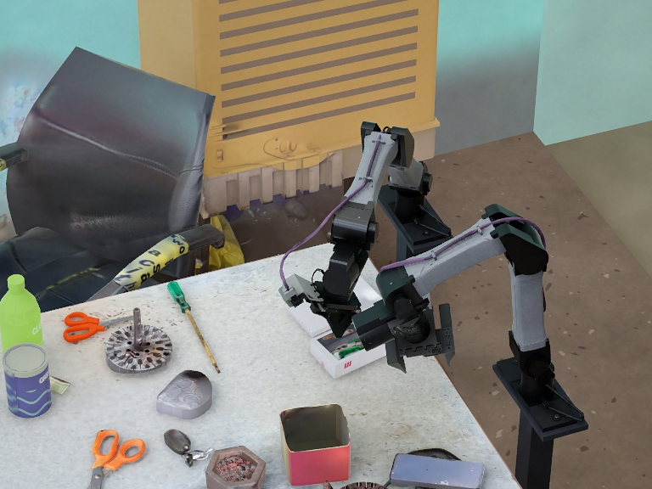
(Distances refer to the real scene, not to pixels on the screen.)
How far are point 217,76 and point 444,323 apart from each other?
1.216 metres

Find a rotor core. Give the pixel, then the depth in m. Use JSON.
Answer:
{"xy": [123, 359], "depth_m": 4.331}

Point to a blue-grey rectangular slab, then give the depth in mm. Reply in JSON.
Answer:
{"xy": [418, 471], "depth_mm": 4101}

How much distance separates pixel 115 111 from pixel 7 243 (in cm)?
43.6

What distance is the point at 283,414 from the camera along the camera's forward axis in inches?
162.53

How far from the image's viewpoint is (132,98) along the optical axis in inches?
194.66

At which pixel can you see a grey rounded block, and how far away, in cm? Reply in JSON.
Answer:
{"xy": [190, 384], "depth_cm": 427.4}

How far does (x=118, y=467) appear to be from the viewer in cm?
412.5

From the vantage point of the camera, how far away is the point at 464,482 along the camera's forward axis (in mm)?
4079

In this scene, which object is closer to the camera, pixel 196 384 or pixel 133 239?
pixel 196 384

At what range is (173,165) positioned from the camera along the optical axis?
488.7 centimetres

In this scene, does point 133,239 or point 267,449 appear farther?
point 133,239

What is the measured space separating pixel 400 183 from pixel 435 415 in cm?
58.3

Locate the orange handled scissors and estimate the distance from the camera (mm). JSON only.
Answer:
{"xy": [112, 461], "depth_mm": 4129}

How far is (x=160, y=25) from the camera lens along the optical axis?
17.531 ft

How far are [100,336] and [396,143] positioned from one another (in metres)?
0.713

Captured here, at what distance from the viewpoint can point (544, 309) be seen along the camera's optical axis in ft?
13.680

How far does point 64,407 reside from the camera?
4.261 meters

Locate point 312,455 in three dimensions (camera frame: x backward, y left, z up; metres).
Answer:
(-4.050, 0.024, -0.388)

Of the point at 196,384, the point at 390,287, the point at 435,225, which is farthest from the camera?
the point at 435,225

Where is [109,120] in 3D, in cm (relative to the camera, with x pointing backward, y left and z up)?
(-497.4, 49.0, 27.9)
